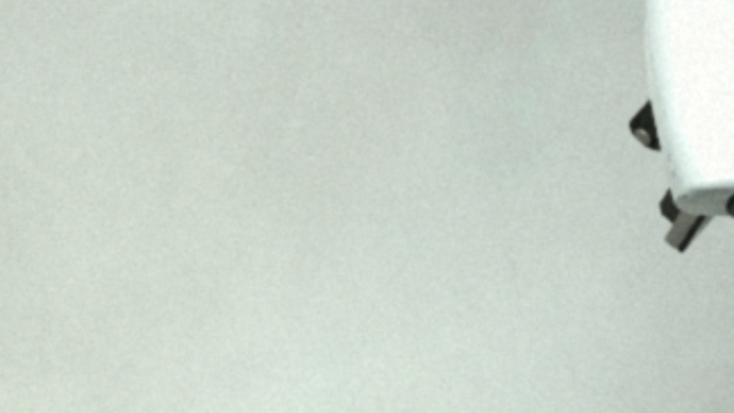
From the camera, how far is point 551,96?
48.51 inches

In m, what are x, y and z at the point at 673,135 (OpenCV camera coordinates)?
(0.069, -0.016, 0.664)

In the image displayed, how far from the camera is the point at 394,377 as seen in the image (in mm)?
1182

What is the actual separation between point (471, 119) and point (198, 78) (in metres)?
0.113

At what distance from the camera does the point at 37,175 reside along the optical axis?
120.0 centimetres

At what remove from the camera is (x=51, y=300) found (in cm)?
118.2

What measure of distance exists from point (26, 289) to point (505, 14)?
23.2 centimetres

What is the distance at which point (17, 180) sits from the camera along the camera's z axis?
1.199 m

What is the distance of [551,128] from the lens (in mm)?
1227

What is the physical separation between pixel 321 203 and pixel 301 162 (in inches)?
0.77

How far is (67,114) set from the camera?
1.211m

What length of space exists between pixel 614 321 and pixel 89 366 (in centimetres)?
21.1

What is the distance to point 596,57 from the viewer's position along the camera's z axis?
1240 mm

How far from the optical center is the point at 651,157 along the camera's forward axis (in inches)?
48.27

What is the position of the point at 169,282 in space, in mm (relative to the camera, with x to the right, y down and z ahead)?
(-79, 30, 1189)

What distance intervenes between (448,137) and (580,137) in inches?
2.15

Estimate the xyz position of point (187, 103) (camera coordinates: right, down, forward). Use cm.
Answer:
(-7.3, -4.2, 121.7)

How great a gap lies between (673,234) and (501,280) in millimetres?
354
